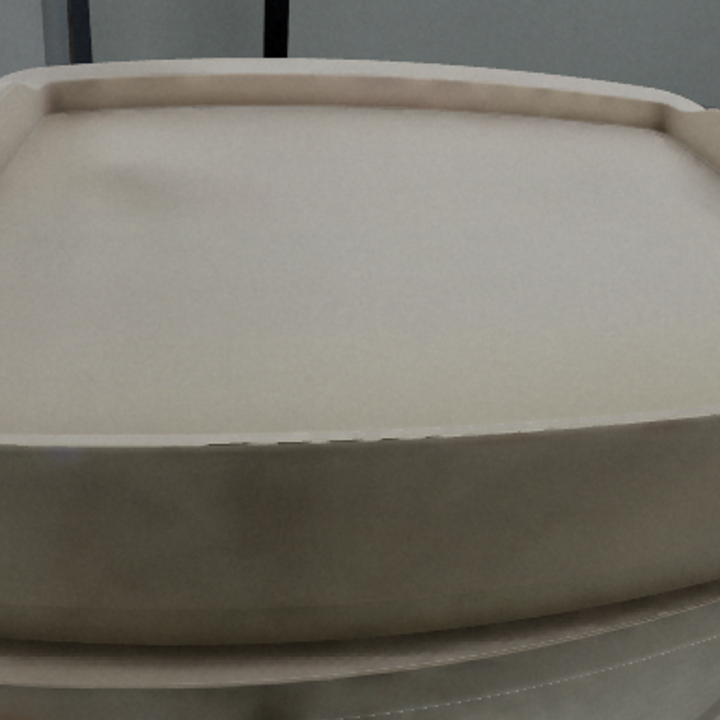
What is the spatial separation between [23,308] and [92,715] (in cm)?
9.2

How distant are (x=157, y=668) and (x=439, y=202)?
156 mm

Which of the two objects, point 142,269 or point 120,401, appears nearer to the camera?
point 120,401

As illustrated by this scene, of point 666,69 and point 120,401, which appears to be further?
point 666,69

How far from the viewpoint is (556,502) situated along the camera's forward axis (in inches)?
3.90

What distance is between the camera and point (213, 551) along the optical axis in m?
0.093

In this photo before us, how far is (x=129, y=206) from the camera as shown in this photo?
188mm

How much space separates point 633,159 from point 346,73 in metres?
0.128

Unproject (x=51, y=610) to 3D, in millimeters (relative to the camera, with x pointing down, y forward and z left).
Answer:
(43, 99, 50)

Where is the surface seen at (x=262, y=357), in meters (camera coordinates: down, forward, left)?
(-0.001, 0.138, 0.020)

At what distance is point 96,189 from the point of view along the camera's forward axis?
7.71 inches

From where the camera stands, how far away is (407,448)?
0.281 ft

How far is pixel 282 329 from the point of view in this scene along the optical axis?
0.481 ft

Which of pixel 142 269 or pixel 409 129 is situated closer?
pixel 142 269

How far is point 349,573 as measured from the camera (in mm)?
101

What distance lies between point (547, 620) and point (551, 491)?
4.1cm

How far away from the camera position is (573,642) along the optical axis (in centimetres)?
12.0
